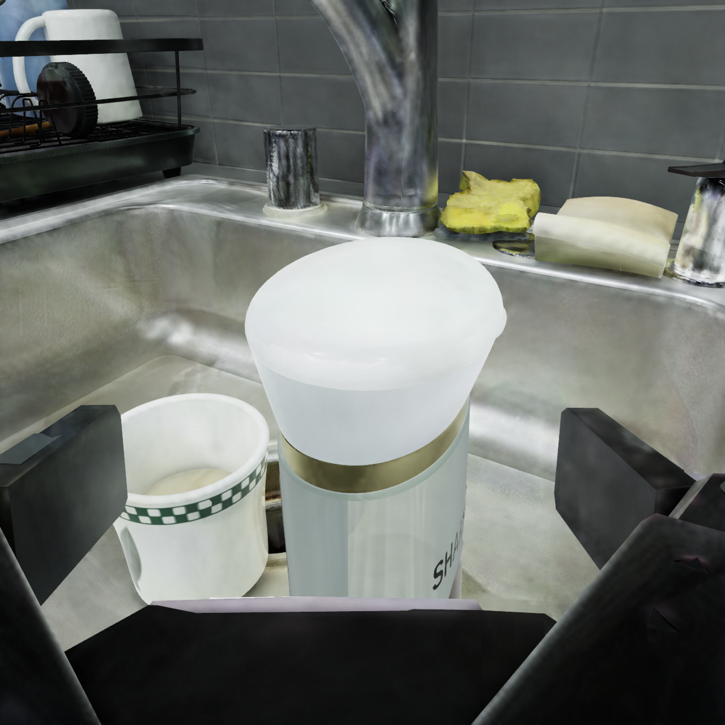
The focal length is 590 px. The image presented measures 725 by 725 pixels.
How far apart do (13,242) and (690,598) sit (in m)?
0.49

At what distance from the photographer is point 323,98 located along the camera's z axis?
0.56 meters

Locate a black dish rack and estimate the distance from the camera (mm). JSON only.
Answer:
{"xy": [111, 45], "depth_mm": 482}

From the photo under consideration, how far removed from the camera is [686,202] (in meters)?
0.45

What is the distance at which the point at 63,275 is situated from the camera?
470 mm

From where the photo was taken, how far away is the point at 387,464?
0.350 feet

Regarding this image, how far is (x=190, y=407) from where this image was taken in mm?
322

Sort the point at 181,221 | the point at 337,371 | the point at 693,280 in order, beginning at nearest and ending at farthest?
the point at 337,371 → the point at 693,280 → the point at 181,221

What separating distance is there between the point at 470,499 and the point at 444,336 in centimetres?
29.2

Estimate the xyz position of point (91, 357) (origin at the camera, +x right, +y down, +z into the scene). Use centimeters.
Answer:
(-23.1, -0.5, 50.2)

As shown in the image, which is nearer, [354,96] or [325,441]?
[325,441]

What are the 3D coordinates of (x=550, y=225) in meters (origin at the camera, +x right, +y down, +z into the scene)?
(0.109, -0.079, 0.341)

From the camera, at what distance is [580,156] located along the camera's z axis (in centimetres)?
46.9

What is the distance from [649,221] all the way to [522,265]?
0.271 feet

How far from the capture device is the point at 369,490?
0.357 ft

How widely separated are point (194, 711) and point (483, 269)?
10.7 cm

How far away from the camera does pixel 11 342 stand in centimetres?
44.8

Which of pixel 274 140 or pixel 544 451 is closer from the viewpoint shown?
pixel 544 451

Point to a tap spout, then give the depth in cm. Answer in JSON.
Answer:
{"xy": [409, 52], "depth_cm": 36.7}
